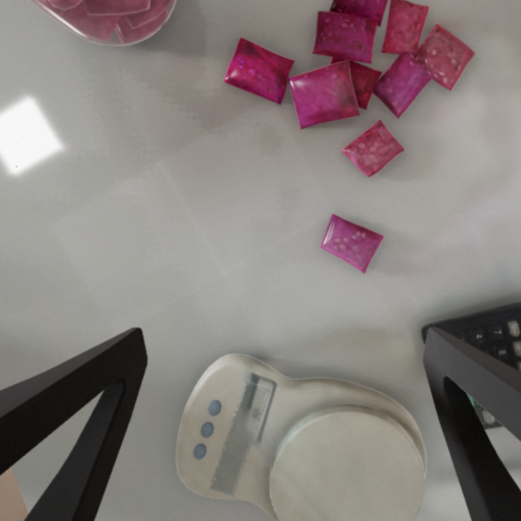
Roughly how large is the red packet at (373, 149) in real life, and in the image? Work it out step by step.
True size ≈ 4.3 cm
Edge pixels: (355, 165), (392, 134)
Size in the image = sqrt((392 - 355)^2 + (165 - 134)^2) = 48 px
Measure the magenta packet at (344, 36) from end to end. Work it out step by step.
True size ≈ 5.1 cm
Edge pixels: (315, 31), (373, 41)
Size in the image = sqrt((373 - 315)^2 + (41 - 31)^2) = 59 px
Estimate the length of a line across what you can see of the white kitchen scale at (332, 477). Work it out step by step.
True size ≈ 22.4 cm
Edge pixels: (181, 420), (424, 482)
Size in the image = sqrt((424 - 181)^2 + (482 - 420)^2) = 251 px
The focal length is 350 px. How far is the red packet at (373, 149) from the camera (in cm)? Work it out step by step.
Depth = focal length * true size / size in the image = 350 * 4.3 / 48 = 31.4 cm
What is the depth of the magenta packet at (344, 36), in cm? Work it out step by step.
Depth = focal length * true size / size in the image = 350 * 5.1 / 59 = 30.3 cm
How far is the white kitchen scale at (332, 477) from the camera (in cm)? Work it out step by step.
Depth = focal length * true size / size in the image = 350 * 22.4 / 251 = 31.2 cm
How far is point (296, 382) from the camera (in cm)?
32.8
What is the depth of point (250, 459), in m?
0.323
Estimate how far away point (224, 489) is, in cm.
32.5
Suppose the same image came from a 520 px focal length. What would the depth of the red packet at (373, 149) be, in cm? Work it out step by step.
Depth = focal length * true size / size in the image = 520 * 4.3 / 48 = 46.6 cm
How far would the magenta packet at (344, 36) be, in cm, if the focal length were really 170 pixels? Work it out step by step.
Depth = focal length * true size / size in the image = 170 * 5.1 / 59 = 14.7 cm
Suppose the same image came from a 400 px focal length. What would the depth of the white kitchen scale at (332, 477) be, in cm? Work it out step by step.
Depth = focal length * true size / size in the image = 400 * 22.4 / 251 = 35.7 cm
